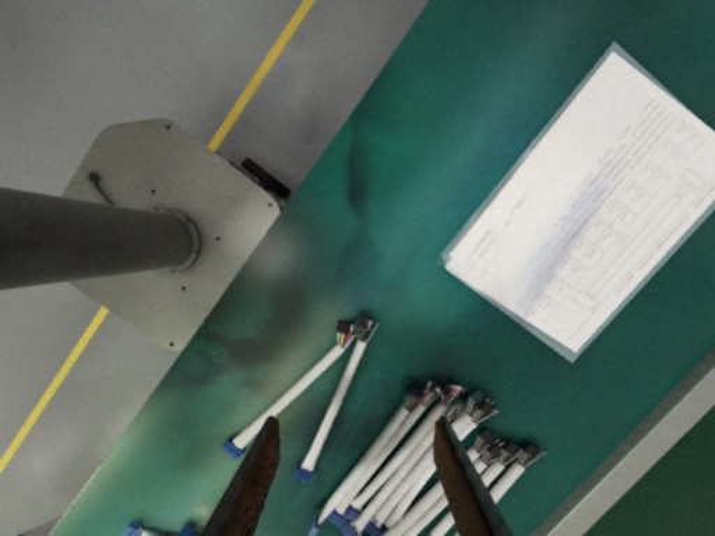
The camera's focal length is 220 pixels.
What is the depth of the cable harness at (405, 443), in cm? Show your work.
Actual size ≈ 23.3 cm
Edge pixels: (345, 516), (456, 383)
Size in the image = sqrt((456 - 345)^2 + (516 - 383)^2) = 173 px
Depth = focal length * actual size / size in the image = 220 * 23.3 / 173 = 29.6 cm
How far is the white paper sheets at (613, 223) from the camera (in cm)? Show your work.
Actual size ≈ 22.5 cm
Edge pixels: (523, 150), (663, 264)
Size in the image = sqrt((663 - 523)^2 + (264 - 150)^2) = 181 px
Depth = focal length * actual size / size in the image = 220 * 22.5 / 181 = 27.3 cm
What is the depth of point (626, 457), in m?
0.286
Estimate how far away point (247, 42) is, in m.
0.896
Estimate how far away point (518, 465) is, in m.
0.287
